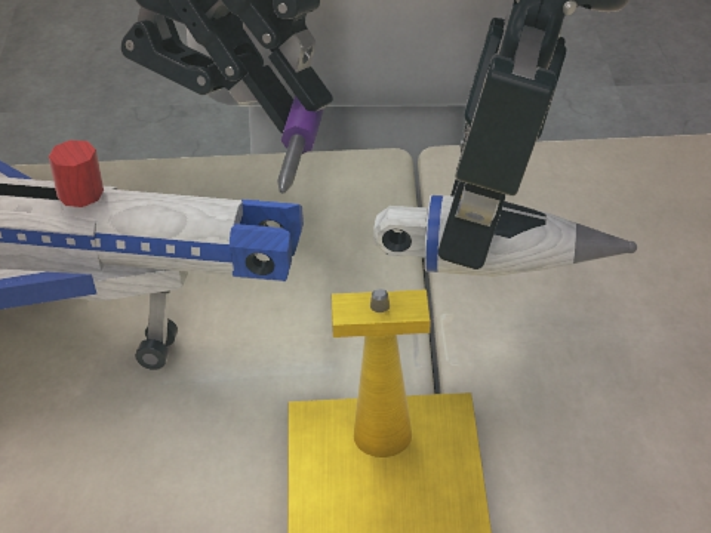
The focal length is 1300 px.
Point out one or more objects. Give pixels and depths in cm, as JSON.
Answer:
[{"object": "wing", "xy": [3, 292], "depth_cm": 61.3}, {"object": "fuselage", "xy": [24, 224], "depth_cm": 61.3}, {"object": "nose", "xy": [551, 234], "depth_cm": 58.9}, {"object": "red-headed rod", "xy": [82, 175], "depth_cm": 59.9}, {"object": "yellow stand", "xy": [381, 450], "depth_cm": 60.5}]

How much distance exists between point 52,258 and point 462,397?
20.8 cm

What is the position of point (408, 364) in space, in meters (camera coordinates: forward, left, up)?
(0.670, -0.027, -0.051)

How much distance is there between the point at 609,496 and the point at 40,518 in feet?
0.862

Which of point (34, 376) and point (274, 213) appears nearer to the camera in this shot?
point (274, 213)

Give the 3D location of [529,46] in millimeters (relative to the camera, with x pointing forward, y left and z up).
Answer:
(532, -71, 90)

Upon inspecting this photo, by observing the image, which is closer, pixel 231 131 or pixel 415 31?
pixel 415 31

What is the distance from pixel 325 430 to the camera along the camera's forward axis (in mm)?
621

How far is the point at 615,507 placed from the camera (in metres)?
0.597

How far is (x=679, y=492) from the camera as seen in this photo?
0.602 meters

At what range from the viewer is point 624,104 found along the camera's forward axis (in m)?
2.436

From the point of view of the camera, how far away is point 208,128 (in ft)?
7.911

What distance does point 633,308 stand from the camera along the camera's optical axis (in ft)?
2.287

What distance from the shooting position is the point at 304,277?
0.724 metres

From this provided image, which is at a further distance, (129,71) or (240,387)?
(129,71)

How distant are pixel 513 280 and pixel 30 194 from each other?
0.860ft

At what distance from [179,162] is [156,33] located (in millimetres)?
115

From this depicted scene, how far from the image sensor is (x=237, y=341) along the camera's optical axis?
687 millimetres
